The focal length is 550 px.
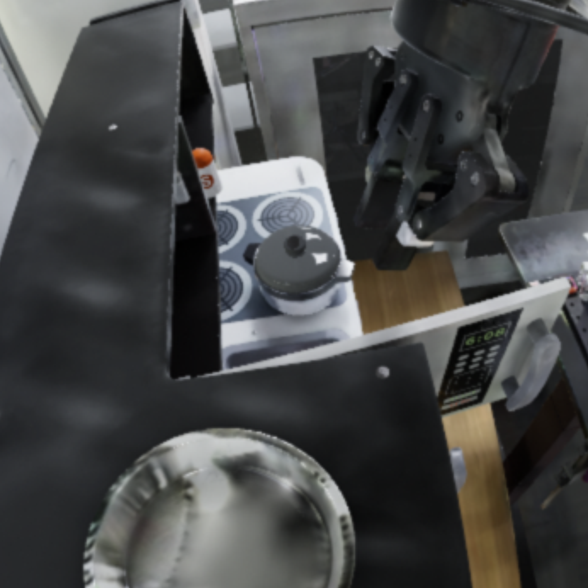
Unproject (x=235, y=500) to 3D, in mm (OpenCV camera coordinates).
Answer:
(-26, 101, 254)

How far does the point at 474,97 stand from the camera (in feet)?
0.71

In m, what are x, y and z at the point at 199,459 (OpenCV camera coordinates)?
(-0.045, 0.082, 0.260)

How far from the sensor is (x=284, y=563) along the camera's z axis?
233 millimetres

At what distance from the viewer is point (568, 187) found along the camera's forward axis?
1492 mm

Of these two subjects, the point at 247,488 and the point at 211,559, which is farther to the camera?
the point at 247,488

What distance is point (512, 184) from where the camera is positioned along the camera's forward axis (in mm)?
219

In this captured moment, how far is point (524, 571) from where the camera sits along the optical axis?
118.5 centimetres

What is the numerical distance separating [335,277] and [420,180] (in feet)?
1.57

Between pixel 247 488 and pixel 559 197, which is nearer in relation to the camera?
pixel 247 488

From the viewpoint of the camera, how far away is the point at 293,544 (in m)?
0.24

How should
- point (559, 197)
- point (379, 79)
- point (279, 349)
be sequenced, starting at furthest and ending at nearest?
point (559, 197) → point (279, 349) → point (379, 79)

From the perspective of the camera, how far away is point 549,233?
3.037 ft

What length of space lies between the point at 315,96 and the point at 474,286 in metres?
0.94

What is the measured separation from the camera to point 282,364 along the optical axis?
12.47 inches

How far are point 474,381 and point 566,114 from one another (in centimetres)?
119.5

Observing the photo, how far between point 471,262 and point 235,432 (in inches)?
62.97

